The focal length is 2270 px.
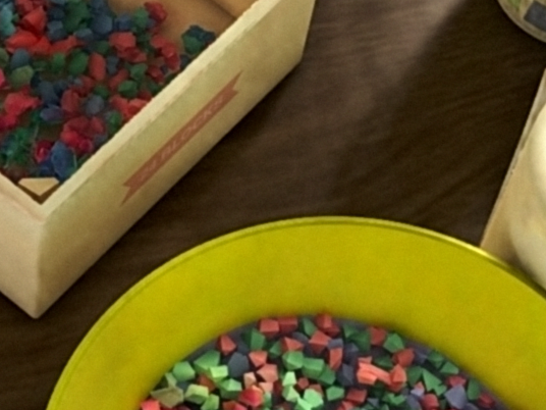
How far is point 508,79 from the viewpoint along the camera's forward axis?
2.530ft

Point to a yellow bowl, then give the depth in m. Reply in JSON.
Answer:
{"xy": [228, 285], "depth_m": 0.660}

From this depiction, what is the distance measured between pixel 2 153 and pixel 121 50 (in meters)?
0.06

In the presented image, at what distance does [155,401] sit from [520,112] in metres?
0.18

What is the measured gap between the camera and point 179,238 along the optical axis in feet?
2.38

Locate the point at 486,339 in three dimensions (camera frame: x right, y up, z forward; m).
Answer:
(0.063, -0.040, 0.671)

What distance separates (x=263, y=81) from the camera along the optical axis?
2.432 ft

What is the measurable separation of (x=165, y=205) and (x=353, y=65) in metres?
0.09

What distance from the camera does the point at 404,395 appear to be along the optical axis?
67.7 cm

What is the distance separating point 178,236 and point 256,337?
7.0 cm

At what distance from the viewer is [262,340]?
26.34 inches

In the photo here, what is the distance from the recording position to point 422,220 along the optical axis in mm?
740

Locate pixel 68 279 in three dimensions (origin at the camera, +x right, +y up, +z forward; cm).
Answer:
(-6.3, -2.3, 70.6)

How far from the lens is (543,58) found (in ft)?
2.55

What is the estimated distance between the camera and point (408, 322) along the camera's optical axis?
0.68 m
